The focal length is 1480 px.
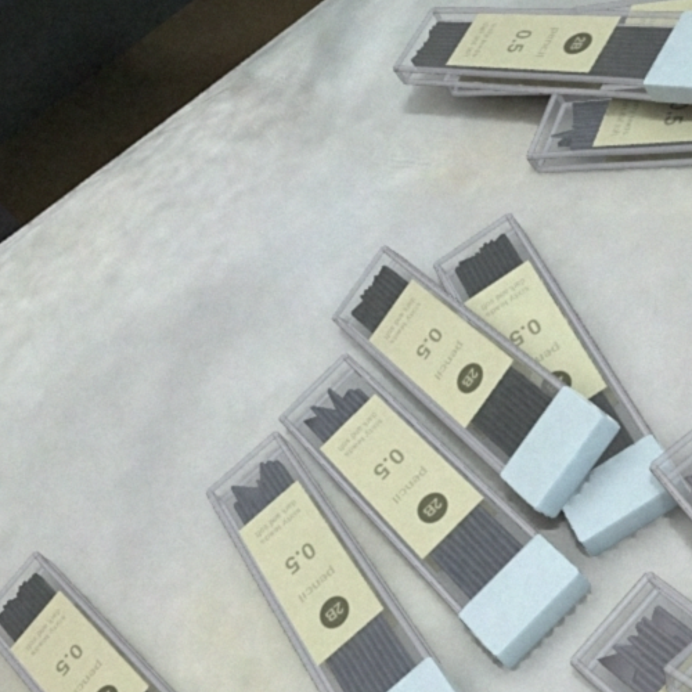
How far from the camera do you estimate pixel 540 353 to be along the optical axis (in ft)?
0.841

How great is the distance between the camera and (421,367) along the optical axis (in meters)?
0.266

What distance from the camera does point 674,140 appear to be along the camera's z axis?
0.269 meters

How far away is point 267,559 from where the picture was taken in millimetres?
262

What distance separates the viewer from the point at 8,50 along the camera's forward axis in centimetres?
140.7

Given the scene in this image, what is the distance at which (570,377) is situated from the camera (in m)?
0.250

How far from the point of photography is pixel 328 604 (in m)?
0.249

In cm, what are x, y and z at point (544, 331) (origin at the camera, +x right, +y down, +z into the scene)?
(3.4, -0.3, 25.9)

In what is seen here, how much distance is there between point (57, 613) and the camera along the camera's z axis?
28.2cm
